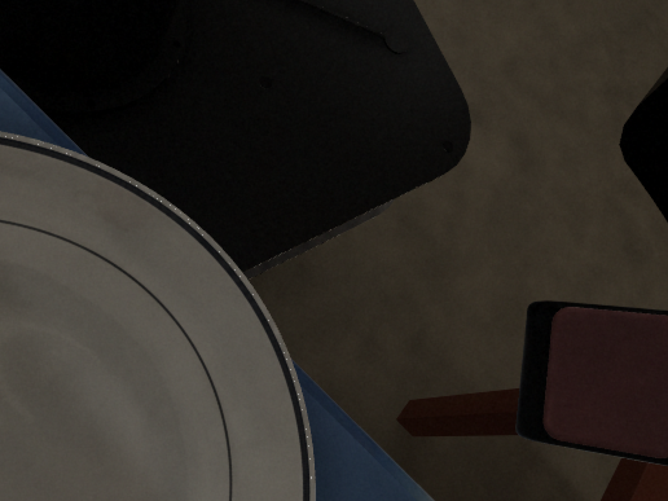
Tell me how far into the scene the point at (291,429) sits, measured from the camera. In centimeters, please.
About 18.1 centimetres.

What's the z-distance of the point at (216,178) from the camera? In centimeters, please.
About 59.3 centimetres.

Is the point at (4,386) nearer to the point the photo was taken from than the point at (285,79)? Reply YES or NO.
YES.

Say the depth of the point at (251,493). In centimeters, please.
About 18.2 centimetres.

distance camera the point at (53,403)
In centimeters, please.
About 17.9 centimetres.

